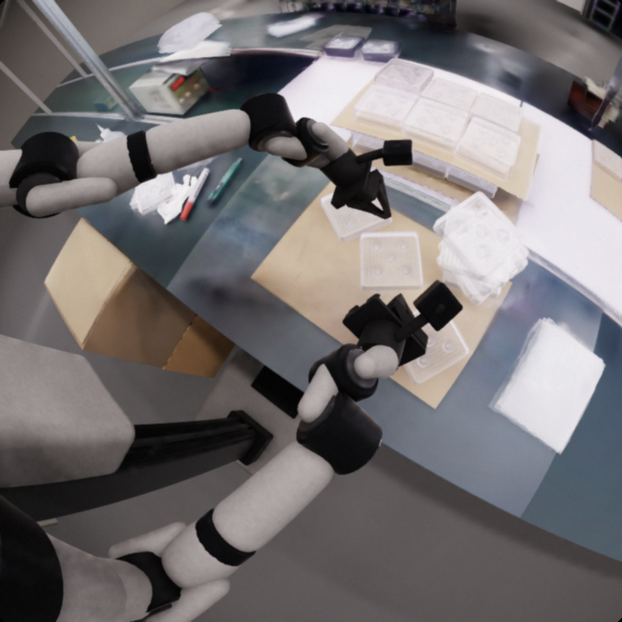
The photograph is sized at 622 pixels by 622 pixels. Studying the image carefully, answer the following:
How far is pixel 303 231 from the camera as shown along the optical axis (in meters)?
0.544

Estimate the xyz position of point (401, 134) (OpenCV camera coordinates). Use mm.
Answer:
(168, -330, 478)

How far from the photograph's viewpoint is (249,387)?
105.2cm

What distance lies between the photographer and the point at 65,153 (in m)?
0.217

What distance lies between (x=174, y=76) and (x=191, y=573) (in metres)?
1.110

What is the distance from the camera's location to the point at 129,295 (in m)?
0.690

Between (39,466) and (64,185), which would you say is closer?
(39,466)

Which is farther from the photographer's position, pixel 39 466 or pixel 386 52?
pixel 386 52

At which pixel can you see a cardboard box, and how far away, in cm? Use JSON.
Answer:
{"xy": [74, 266], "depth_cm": 70.4}

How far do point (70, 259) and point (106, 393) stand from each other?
26.78 inches

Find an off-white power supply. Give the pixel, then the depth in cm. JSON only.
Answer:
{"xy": [159, 88], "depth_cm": 66.6}

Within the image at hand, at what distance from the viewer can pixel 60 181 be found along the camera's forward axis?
0.219m

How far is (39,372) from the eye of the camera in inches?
9.22

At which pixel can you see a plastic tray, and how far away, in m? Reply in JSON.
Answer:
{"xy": [486, 225], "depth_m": 0.353}

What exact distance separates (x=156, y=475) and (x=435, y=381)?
526 millimetres

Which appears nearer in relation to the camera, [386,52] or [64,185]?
[64,185]

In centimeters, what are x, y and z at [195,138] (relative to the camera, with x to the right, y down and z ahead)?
(-12.9, -19.3, 28.2)

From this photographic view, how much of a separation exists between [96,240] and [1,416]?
28.65 inches

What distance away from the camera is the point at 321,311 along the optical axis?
19.54 inches

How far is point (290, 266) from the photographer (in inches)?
20.87
